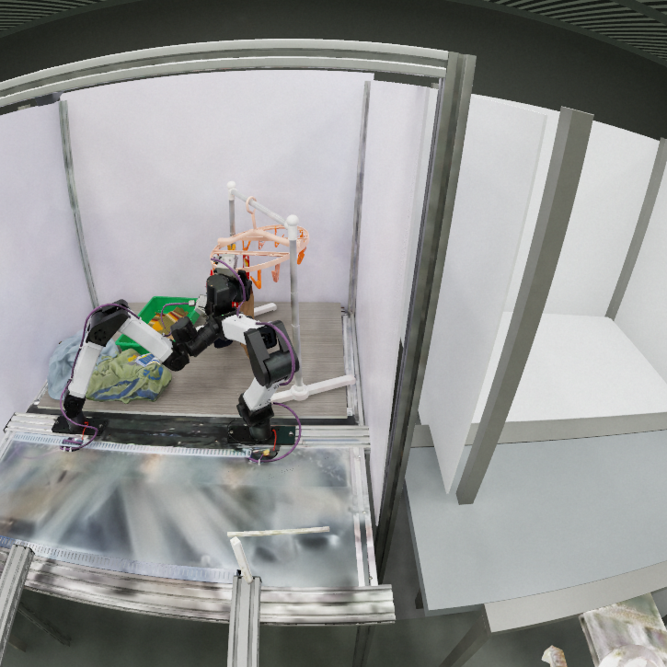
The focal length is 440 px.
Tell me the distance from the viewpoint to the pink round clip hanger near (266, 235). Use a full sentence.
The estimated depth of the pink round clip hanger near (266, 235) from the camera is 138.0 cm.
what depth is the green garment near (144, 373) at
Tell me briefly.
The green garment near (144, 373) sits 140.8 cm from the camera.
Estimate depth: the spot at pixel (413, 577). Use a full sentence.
Relative to the camera, the spot at pixel (413, 577) sits at a depth of 159.5 cm.
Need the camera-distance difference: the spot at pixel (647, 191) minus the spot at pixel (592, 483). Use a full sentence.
Depth-wise, the spot at pixel (647, 191) exceeds the spot at pixel (592, 483) by 49.3 cm.
